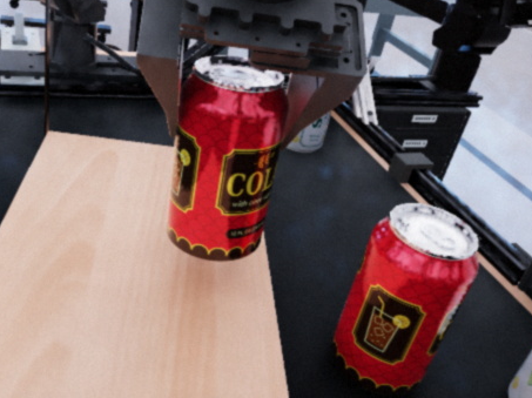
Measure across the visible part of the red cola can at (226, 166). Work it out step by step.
Physical size ≈ 12.9 cm
Endpoints: (216, 261), (239, 57)
Size in the image = sqrt((239 - 216)^2 + (261 - 57)^2) = 205 px
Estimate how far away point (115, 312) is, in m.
0.354
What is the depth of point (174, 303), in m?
0.369
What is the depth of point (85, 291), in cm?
36.5
